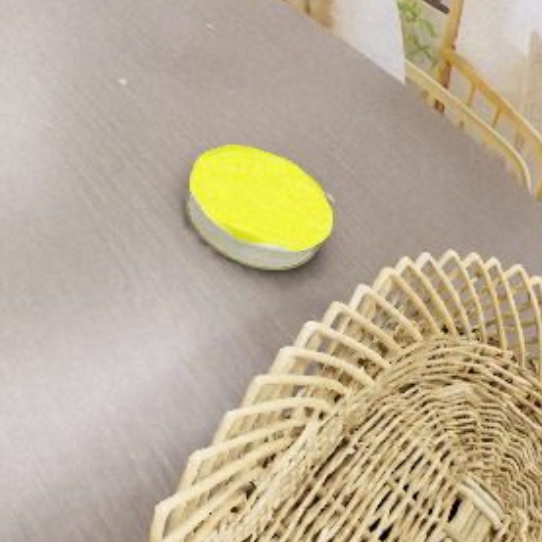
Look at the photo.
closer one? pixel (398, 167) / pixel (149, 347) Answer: pixel (149, 347)
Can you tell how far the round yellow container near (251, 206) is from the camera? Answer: 30.8 cm
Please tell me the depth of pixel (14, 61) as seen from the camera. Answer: 37.0 cm
